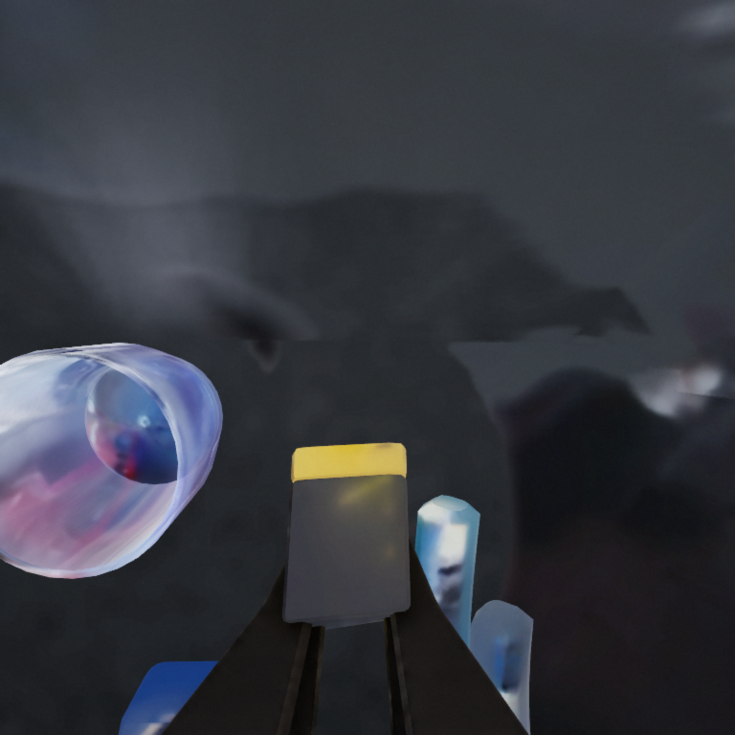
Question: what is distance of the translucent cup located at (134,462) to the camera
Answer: 8.9 inches

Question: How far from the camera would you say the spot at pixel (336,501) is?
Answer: 3.7 inches

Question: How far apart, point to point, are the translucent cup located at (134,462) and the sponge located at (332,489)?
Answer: 6.3 inches

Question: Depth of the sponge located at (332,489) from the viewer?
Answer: 3.8 inches

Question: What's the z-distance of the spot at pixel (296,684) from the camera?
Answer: 3.4 inches

